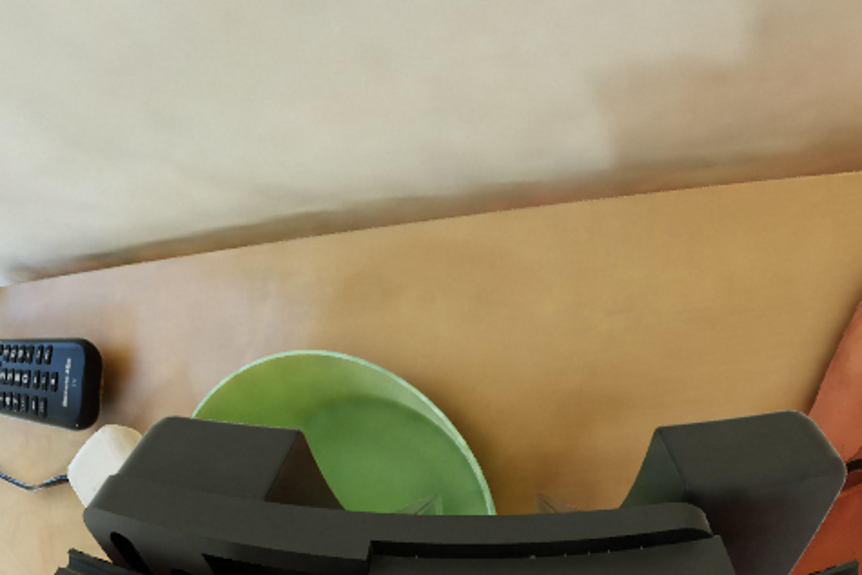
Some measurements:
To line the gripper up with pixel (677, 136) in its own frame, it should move 86mm to the right and 95mm up.
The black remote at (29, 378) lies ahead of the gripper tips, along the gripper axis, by 53mm.
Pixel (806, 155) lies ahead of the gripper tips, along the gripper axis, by 130mm.
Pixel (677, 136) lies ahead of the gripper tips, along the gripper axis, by 112mm.
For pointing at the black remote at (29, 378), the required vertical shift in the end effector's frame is down.
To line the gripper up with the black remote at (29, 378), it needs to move 258mm to the left.
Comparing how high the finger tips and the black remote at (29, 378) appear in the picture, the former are lower.
